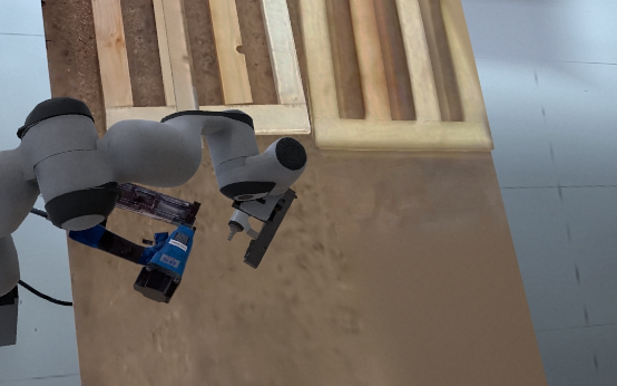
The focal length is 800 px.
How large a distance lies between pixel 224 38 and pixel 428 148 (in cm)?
64.7

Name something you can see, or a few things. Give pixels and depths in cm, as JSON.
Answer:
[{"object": "light wooden strip", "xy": [173, 7], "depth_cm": 211.7}]

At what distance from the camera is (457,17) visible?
2.448 meters

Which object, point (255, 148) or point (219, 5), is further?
point (219, 5)

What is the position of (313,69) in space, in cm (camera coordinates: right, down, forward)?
(1.4, -34.1, 221.9)

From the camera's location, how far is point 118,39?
2049 millimetres

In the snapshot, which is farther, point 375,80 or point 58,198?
point 375,80

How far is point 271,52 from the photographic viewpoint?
2192 mm

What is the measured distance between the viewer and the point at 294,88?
218.1cm

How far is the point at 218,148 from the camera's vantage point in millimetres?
1567

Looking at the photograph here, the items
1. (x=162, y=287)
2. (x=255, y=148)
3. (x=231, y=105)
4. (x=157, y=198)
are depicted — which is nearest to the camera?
(x=255, y=148)

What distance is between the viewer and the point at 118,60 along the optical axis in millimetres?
2032

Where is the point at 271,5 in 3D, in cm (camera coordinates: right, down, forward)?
(-10.4, -52.3, 223.7)

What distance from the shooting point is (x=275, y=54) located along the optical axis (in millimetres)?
2194

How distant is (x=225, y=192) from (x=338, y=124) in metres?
0.695

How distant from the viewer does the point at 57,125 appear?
1254 mm

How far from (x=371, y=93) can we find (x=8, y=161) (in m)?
1.218

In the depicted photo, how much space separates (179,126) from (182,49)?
75.8cm
